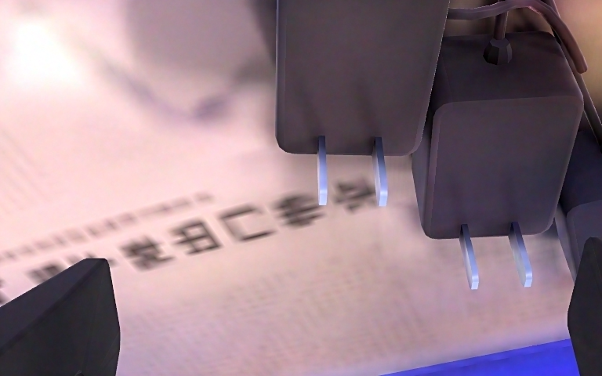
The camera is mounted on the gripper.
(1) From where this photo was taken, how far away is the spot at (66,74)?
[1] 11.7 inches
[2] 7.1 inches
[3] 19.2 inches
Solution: 2
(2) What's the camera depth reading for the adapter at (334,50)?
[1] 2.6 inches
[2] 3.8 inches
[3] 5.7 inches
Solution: 3
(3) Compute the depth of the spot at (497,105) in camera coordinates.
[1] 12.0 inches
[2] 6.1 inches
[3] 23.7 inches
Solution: 2
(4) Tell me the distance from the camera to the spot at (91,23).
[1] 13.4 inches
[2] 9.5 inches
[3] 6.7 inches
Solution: 3
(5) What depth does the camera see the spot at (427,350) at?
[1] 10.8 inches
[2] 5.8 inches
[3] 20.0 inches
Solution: 1
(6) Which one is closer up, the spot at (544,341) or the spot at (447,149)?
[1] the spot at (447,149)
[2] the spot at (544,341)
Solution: 1
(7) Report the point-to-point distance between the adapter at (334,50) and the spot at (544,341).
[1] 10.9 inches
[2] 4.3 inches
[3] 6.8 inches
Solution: 3
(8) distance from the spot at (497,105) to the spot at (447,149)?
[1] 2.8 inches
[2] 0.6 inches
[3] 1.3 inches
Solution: 2
